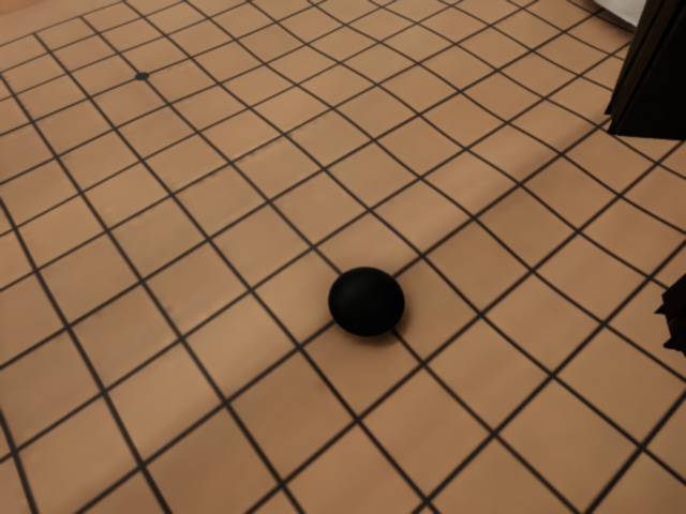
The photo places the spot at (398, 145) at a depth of 17.1 cm.
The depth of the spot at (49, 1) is 25.0 cm.
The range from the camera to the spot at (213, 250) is 14.6 cm.
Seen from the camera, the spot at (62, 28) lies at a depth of 22.8 cm.
